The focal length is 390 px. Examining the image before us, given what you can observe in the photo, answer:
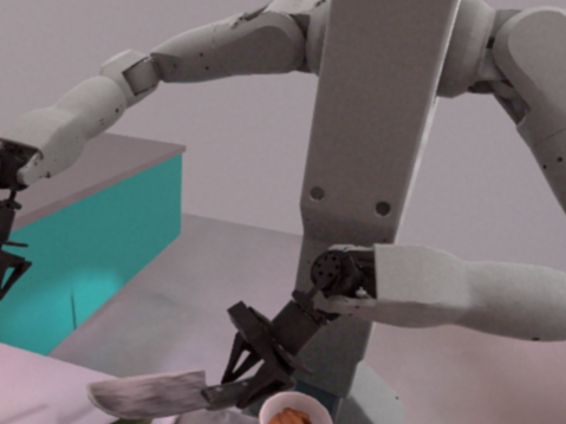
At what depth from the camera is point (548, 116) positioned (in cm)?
60.9

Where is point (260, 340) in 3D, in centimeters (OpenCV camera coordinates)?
(-3.1, 17.3, 51.4)

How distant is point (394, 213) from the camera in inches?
26.91

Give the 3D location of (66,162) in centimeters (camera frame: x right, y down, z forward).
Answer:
(-42.4, -9.6, 74.8)

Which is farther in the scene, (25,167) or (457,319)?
(25,167)

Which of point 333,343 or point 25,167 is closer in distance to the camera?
point 25,167

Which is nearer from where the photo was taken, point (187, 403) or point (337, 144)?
point (187, 403)

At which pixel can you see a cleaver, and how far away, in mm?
(108, 396), 474 mm

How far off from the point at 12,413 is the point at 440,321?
0.66 metres

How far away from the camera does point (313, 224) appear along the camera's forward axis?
2.566ft

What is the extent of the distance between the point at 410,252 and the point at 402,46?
31.1cm

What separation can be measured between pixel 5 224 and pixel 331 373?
2.415 ft

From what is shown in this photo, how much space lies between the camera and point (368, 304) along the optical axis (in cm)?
50.5

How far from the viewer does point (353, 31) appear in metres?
0.63

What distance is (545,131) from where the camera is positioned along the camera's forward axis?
0.62 metres

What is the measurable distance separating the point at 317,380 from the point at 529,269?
1.849 feet

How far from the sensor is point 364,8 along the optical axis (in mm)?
614

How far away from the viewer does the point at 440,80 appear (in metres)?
0.68
